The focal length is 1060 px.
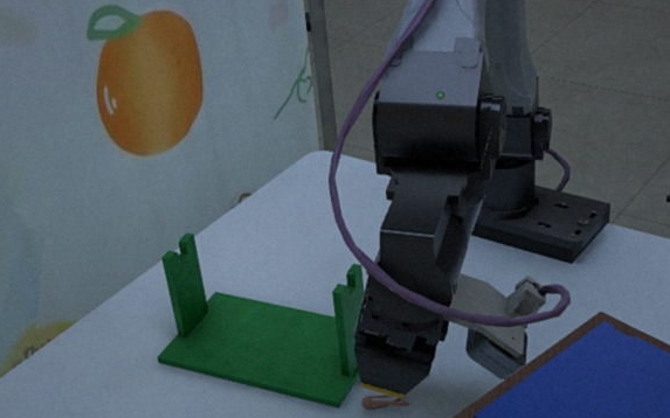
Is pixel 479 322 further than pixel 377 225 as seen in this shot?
No

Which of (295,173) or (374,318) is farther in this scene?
(295,173)

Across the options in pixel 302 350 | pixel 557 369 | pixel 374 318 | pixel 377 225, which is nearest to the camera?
pixel 557 369

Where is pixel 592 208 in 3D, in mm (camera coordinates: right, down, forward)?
(263, 0, 1095)

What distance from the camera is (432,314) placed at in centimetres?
70.1

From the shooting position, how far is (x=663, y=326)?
971 millimetres

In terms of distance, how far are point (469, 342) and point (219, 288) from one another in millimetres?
349

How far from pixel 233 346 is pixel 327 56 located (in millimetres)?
651

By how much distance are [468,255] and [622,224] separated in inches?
57.13

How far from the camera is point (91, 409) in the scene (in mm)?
942

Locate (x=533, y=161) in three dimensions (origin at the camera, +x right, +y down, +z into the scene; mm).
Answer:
(200, -48, 1078)

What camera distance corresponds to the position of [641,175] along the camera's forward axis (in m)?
2.628

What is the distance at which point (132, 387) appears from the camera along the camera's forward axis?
963mm

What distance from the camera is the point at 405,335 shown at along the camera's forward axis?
2.563 ft

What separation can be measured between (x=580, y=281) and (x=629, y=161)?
173.5 cm

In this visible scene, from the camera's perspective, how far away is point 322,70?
5.043ft

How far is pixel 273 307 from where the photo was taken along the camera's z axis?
1034 mm

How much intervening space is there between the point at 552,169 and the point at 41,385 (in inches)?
75.56

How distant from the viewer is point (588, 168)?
2.680 m

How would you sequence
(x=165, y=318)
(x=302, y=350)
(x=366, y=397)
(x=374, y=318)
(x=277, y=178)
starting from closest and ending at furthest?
(x=374, y=318) → (x=366, y=397) → (x=302, y=350) → (x=165, y=318) → (x=277, y=178)

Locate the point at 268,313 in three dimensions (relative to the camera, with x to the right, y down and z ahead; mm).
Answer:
(-65, 102, 1027)

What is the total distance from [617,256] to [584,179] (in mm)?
1607

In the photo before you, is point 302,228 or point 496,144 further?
point 302,228
